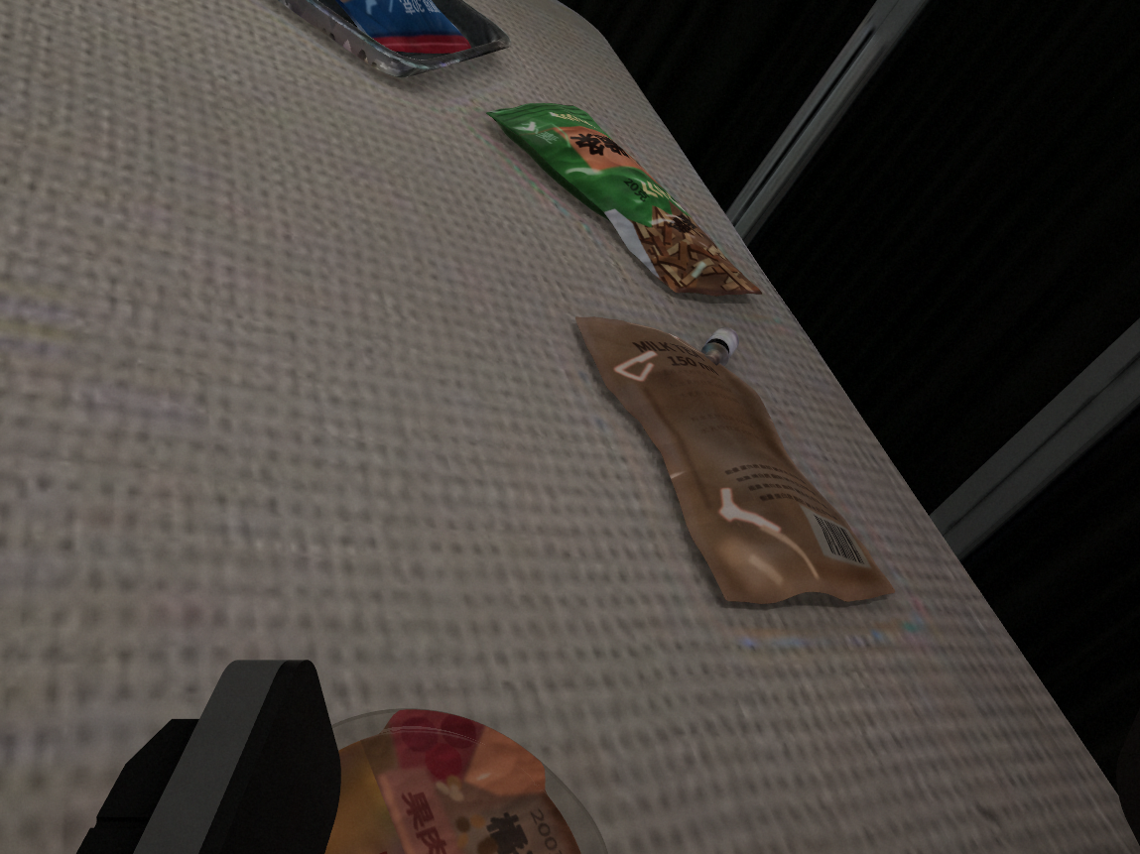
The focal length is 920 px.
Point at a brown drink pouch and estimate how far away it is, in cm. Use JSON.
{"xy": [796, 540], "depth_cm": 41.2}
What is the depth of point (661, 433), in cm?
44.5
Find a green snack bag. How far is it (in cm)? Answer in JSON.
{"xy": [588, 171], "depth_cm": 60.2}
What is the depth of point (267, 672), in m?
0.09
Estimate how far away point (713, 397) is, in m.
0.47
